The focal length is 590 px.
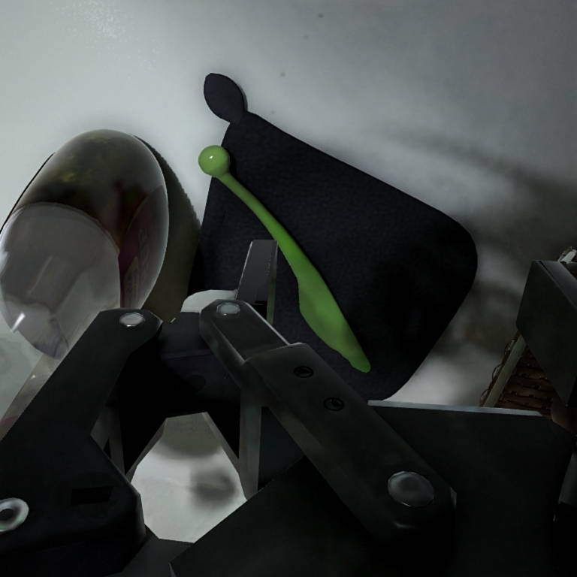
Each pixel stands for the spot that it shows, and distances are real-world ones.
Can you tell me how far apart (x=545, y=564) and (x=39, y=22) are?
0.952 feet

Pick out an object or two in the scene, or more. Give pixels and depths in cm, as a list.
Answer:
- green utensil (331, 321): 33.2 cm

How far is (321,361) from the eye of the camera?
9.7 cm

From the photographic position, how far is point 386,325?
1.104 feet

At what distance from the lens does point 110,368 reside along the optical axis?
100 mm

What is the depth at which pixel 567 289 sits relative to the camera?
14.1cm

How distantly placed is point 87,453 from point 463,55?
0.249 meters

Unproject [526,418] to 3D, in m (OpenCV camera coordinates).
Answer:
(0.040, 0.022, 0.099)

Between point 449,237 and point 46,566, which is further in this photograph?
point 449,237

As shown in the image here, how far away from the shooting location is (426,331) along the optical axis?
1.113 feet

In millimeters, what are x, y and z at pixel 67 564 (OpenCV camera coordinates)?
(-27, 33, 71)

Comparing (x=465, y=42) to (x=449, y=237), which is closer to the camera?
(x=465, y=42)

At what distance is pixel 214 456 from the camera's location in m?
0.437

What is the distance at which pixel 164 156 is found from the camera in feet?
0.994

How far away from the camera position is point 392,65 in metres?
0.270

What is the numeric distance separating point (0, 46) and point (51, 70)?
0.024 m

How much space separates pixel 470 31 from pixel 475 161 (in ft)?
0.206

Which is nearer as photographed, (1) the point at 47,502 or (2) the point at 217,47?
(1) the point at 47,502
